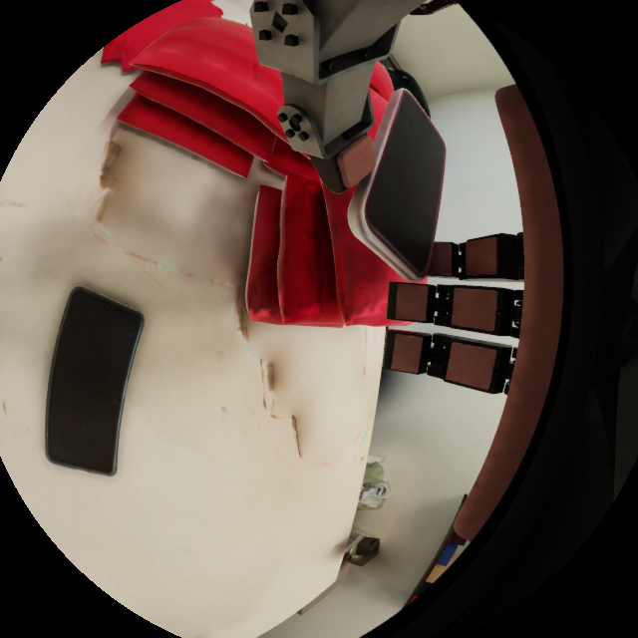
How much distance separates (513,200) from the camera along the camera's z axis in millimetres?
1208

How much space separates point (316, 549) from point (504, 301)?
690 mm

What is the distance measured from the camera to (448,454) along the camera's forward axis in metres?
1.369

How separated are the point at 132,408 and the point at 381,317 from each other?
26.7 cm

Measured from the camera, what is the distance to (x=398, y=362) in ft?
0.483

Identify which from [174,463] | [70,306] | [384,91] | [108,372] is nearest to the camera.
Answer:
[70,306]

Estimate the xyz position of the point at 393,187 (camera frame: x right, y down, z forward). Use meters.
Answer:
(0.042, -0.075, 0.118)

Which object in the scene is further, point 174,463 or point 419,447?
point 419,447

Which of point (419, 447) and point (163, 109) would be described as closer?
point (163, 109)

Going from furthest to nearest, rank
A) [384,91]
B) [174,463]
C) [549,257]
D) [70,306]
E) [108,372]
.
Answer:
[384,91]
[174,463]
[108,372]
[70,306]
[549,257]

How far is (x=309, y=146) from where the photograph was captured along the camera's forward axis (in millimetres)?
77

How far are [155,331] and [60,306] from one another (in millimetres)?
103

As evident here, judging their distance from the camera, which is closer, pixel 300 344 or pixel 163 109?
pixel 163 109

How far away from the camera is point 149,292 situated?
0.192 metres

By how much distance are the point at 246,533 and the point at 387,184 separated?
18.89 inches

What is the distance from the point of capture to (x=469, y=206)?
57.12 inches

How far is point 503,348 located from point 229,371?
269mm

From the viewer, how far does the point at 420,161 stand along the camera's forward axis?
13.4 cm

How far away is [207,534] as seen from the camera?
0.217m

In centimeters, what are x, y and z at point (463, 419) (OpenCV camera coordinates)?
(100.2, 69.7, 135.6)

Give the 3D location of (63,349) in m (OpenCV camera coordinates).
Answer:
(-0.214, 0.025, 0.116)

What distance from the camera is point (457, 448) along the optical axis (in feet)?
4.388

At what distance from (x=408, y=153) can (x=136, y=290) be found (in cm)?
25.4
